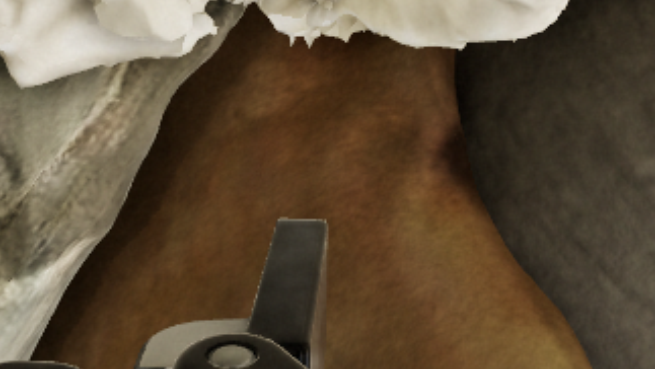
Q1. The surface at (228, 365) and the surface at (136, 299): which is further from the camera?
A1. surface at (136, 299)

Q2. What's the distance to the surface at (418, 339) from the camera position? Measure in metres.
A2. 0.229

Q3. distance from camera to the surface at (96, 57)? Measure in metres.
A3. 0.245

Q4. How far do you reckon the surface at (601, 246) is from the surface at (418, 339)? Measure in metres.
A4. 0.044

